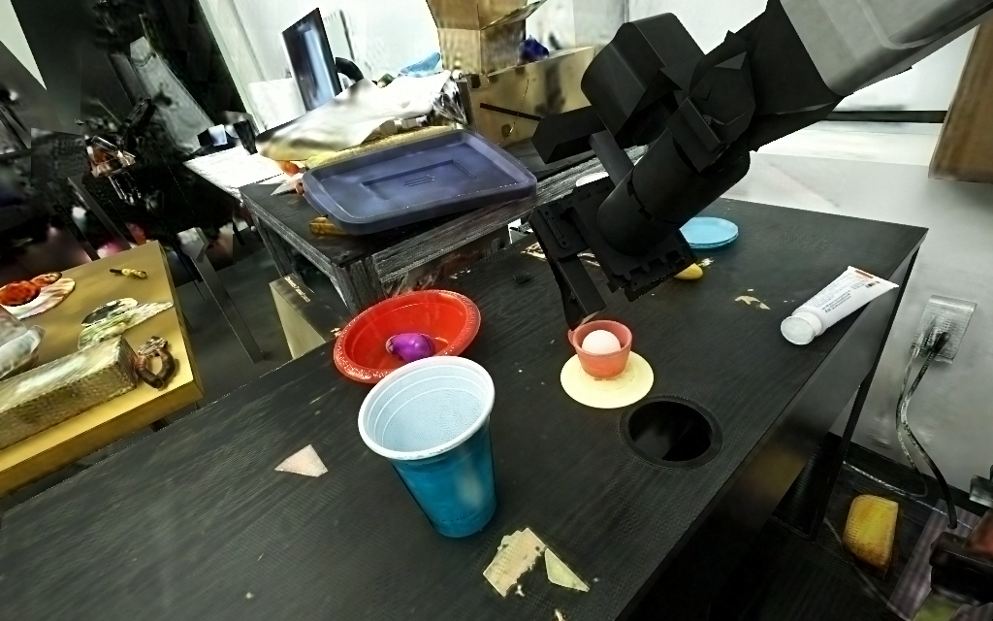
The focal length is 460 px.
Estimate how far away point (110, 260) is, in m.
1.056
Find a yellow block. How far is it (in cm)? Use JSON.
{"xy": [866, 549], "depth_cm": 92.4}
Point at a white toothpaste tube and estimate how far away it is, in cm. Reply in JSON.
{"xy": [867, 289], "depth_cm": 50.8}
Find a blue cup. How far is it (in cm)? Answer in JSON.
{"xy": [425, 451], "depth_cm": 28.3}
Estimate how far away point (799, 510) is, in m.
1.076
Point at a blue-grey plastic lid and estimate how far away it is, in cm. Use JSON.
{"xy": [432, 184], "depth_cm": 80.4}
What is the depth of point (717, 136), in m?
0.234
